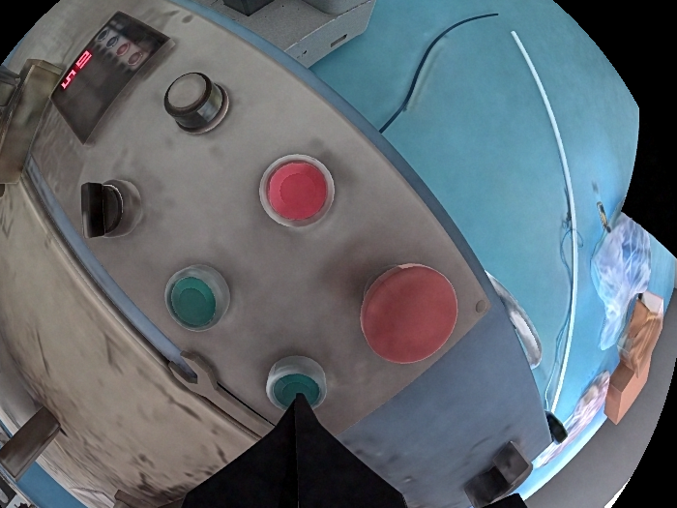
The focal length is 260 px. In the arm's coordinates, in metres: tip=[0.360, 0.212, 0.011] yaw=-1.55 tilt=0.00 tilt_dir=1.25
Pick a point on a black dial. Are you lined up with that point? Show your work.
Black dial: pixel (197, 106)
Spot straight below the gripper: (300, 389)
Offset right in the picture ~ -0.040 m
Offset up in the picture ~ 0.128 m
Picture right, in the arm's axes = (cos(yaw), sin(yaw)) = (cos(-1.55), sin(-1.55)) = (0.021, -1.000)
Picture up, in the arm's axes = (-sin(yaw), cos(yaw)) = (1.000, 0.021)
Move = offset right * picture right + offset up * picture up = -0.040 * (0.021, -1.000) + 0.128 * (1.000, 0.021) = (0.127, 0.043) m
New position = tip + move = (0.360, 0.212) + (0.127, 0.043) = (0.487, 0.255) m
Length of the move = sqrt(0.127**2 + 0.043**2) = 0.134 m
Lined up (within 0.02 m)? 0.134 >= 0.02, so no
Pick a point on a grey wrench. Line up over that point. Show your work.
Grey wrench: pixel (220, 398)
Spot straight below the gripper: (300, 389)
Offset right in the picture ~ -0.045 m
Offset up in the picture ~ -0.015 m
Picture right, in the arm's axes = (cos(yaw), sin(yaw)) = (cos(-1.55), sin(-1.55)) = (0.021, -1.000)
Picture up, in the arm's axes = (-sin(yaw), cos(yaw)) = (1.000, 0.021)
Move = offset right * picture right + offset up * picture up = -0.045 * (0.021, -1.000) + (-0.015) * (1.000, 0.021) = (-0.016, 0.045) m
New position = tip + move = (0.360, 0.212) + (-0.016, 0.045) = (0.344, 0.257) m
Length of the move = sqrt((-0.016)**2 + 0.045**2) = 0.048 m
Lined up before the move (within 0.02 m)? 0.048 >= 0.02, so no
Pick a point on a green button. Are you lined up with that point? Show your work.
Green button: pixel (190, 293)
Spot straight below the gripper: (300, 389)
Offset right in the picture ~ -0.049 m
Offset up in the picture ~ 0.049 m
Picture right, in the arm's axes = (cos(yaw), sin(yaw)) = (cos(-1.55), sin(-1.55)) = (0.021, -1.000)
Picture up, in the arm's axes = (-sin(yaw), cos(yaw)) = (1.000, 0.021)
Move = offset right * picture right + offset up * picture up = -0.049 * (0.021, -1.000) + 0.049 * (1.000, 0.021) = (0.048, 0.050) m
New position = tip + move = (0.360, 0.212) + (0.048, 0.050) = (0.408, 0.262) m
Length of the move = sqrt(0.048**2 + 0.050**2) = 0.069 m
Lined up (within 0.02 m)? 0.069 >= 0.02, so no
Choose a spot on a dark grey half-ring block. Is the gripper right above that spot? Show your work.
Dark grey half-ring block: pixel (486, 483)
Spot straight below the gripper: (300, 389)
Offset right in the picture ~ 0.181 m
Offset up in the picture ~ -0.148 m
Picture right, in the arm's axes = (cos(yaw), sin(yaw)) = (cos(-1.55), sin(-1.55)) = (0.021, -1.000)
Picture up, in the arm's axes = (-sin(yaw), cos(yaw)) = (1.000, 0.021)
Move = offset right * picture right + offset up * picture up = 0.181 * (0.021, -1.000) + (-0.148) * (1.000, 0.021) = (-0.144, -0.184) m
New position = tip + move = (0.360, 0.212) + (-0.144, -0.184) = (0.216, 0.028) m
Length of the move = sqrt((-0.144)**2 + (-0.184)**2) = 0.234 m
Lined up (within 0.02 m)? 0.234 >= 0.02, so no
